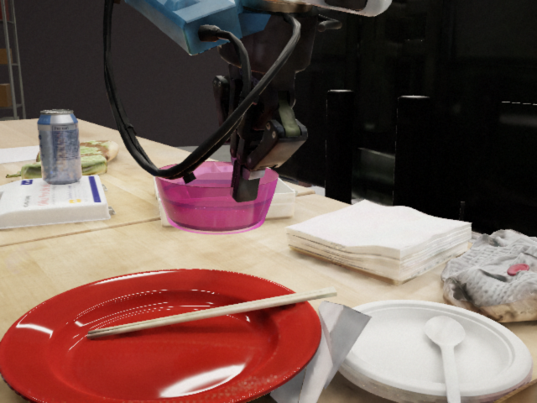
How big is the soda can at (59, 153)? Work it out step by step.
Physical size ~ 12.8 cm
Endpoints: (56, 110), (62, 184)
Size in pixels = sqrt((62 - 56)**2 + (184 - 110)**2) = 74 px
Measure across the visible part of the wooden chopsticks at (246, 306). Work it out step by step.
Physical size ~ 22.4 cm
Endpoints: (88, 333), (336, 291)
Size in pixels = sqrt((336 - 88)**2 + (333 - 291)**2) = 252 px
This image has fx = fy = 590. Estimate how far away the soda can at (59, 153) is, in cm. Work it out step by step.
Distance = focal length * physical size / size in pixels = 590 * 12.8 / 74 = 102.1 cm
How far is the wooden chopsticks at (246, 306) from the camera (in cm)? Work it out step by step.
Distance = focal length * physical size / size in pixels = 590 * 22.4 / 252 = 52.4 cm
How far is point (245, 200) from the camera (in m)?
0.523
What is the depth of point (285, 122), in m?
0.443
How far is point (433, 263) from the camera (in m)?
0.687
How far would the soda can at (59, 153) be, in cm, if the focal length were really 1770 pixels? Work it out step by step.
Distance = focal length * physical size / size in pixels = 1770 * 12.8 / 74 = 306.2 cm
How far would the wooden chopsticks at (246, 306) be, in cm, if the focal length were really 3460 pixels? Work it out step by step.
Distance = focal length * physical size / size in pixels = 3460 * 22.4 / 252 = 307.6 cm
